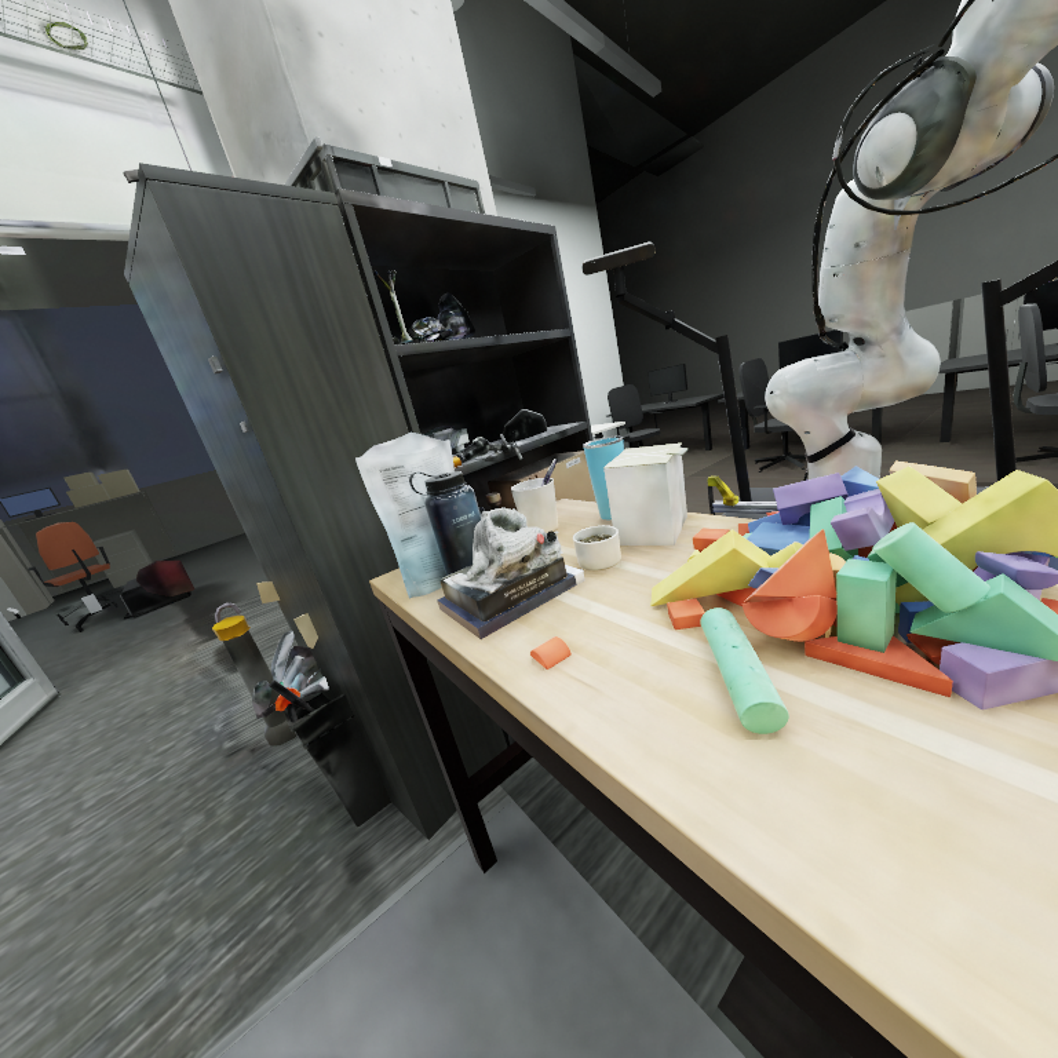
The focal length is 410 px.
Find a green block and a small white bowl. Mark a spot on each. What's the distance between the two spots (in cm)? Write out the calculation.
Green block: pixel (1000, 617), depth ≈ 33.2 cm
Small white bowl: pixel (595, 539), depth ≈ 75.4 cm
Gap across the image ≈ 26.2 cm
Depth gap = 75.4 − 33.2 = 42.2 cm
Total distance = √(gap across the image² + depth gap²) = √(26.2² + 42.2²) = 49.7 cm
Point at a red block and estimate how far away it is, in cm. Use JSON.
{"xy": [792, 580], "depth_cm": 42.0}
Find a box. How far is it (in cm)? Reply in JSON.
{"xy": [656, 517], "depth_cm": 74.8}
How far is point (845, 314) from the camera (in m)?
0.65
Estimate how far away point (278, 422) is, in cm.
96.6
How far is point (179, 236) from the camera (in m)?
0.82
